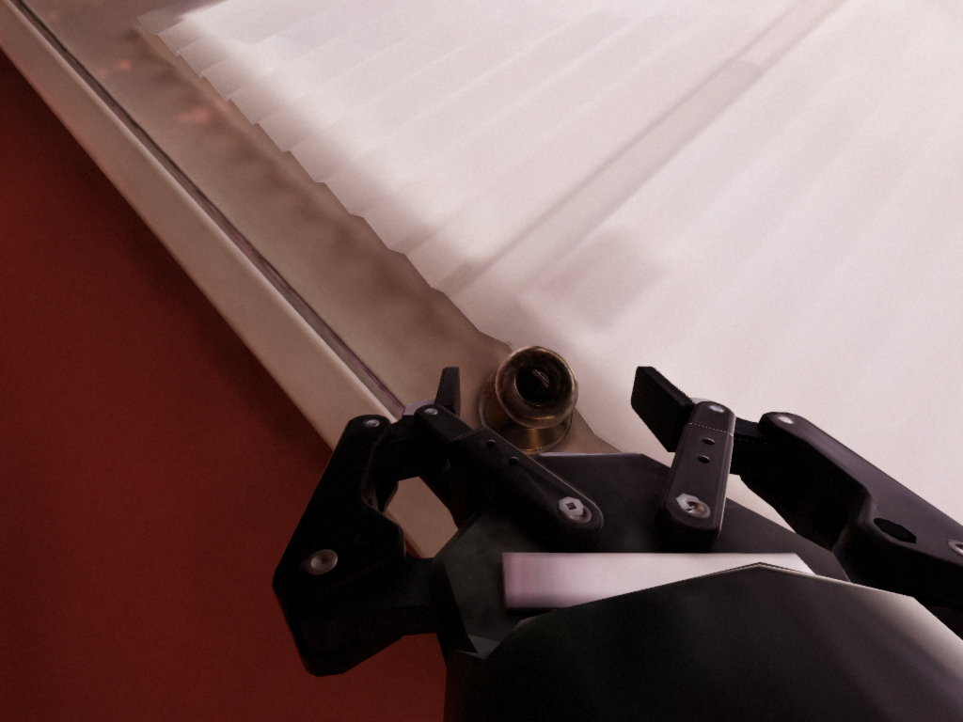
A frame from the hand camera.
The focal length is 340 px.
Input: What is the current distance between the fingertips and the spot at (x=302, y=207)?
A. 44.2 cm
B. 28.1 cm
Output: B. 28.1 cm
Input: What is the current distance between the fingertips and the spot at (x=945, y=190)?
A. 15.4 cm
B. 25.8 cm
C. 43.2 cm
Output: C. 43.2 cm
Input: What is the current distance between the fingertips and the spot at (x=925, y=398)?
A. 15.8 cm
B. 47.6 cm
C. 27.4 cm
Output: C. 27.4 cm
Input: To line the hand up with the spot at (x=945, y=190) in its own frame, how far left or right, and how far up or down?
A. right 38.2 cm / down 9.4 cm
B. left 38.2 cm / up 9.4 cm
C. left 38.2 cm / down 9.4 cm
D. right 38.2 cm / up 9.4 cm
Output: D. right 38.2 cm / up 9.4 cm
